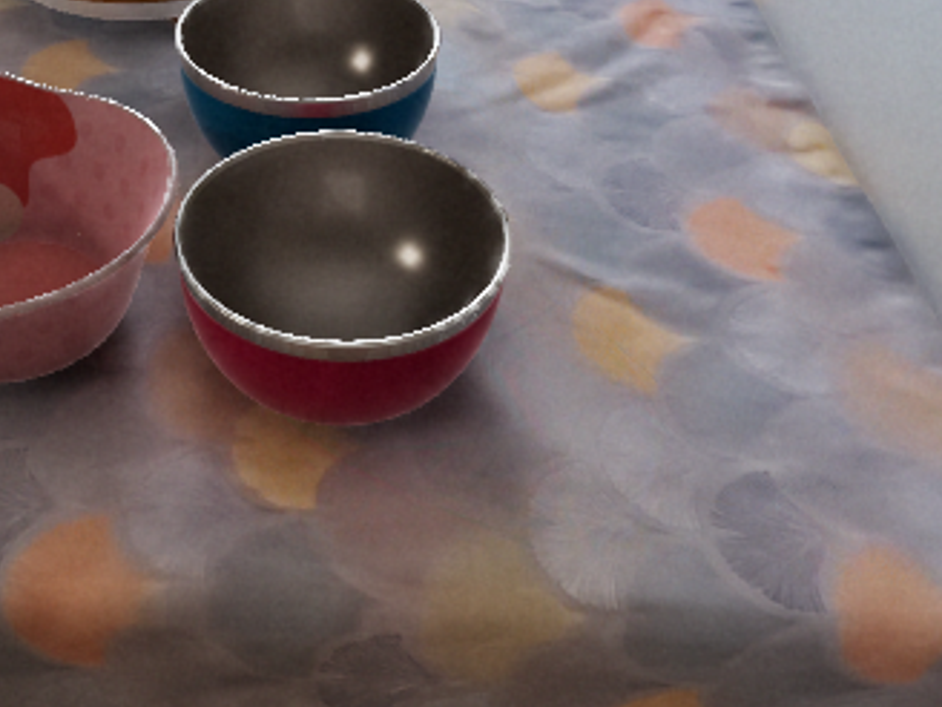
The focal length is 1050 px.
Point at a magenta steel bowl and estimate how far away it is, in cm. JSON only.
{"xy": [409, 280], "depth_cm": 43.6}
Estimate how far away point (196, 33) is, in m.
0.509
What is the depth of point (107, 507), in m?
0.364
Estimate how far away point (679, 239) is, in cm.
48.5
